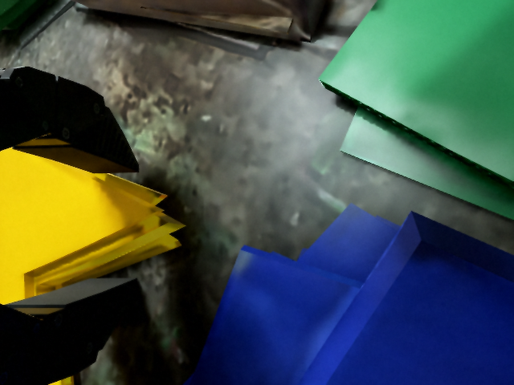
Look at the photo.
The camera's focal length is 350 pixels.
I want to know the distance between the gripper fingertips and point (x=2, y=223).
8.5 cm
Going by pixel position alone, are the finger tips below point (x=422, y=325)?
No
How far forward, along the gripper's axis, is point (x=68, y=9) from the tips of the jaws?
6.9 cm
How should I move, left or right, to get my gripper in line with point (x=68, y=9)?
Left
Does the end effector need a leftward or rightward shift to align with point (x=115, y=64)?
Left
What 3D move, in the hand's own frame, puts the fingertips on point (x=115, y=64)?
Left 2.2 cm, up 11.4 cm, forward 3.3 cm
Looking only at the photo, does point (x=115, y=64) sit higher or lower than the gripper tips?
Higher
